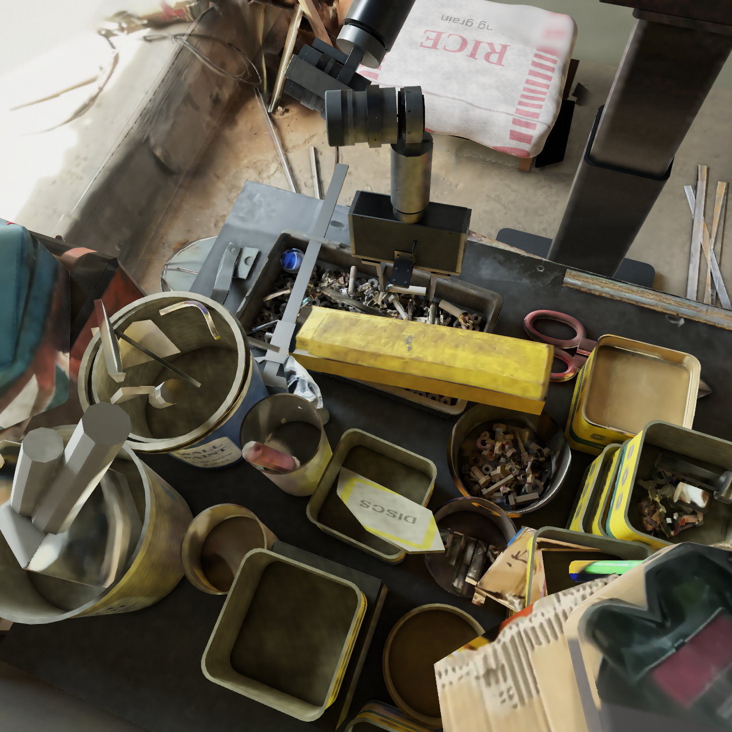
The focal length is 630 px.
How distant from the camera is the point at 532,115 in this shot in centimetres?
180.7

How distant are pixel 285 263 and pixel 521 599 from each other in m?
0.602

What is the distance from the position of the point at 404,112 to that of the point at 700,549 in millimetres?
508

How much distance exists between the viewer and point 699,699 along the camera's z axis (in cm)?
46.8

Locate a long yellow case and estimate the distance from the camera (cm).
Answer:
[431,357], 80.0 cm

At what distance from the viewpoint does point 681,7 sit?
0.882 metres

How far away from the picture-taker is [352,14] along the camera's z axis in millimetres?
907

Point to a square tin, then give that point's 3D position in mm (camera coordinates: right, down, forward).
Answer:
(380, 476), at (20, 150, 855)

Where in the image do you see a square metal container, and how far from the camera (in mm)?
(613, 406), 801 mm

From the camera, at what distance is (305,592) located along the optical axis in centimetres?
69.5

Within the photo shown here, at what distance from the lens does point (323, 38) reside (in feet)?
6.662

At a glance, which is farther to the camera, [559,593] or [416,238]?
[416,238]

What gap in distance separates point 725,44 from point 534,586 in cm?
82.3

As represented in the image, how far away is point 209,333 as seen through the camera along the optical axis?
87.4 centimetres

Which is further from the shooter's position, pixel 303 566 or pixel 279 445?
pixel 279 445

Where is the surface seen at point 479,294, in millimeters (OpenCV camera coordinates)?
(167, -105, 922)

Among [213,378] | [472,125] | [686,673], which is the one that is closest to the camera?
[686,673]

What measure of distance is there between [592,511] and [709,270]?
1.461 meters

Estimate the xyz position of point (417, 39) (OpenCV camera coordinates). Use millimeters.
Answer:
(156, -994, 1912)

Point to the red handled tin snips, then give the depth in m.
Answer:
[585,347], 0.915 m

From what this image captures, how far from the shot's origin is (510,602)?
2.183 ft
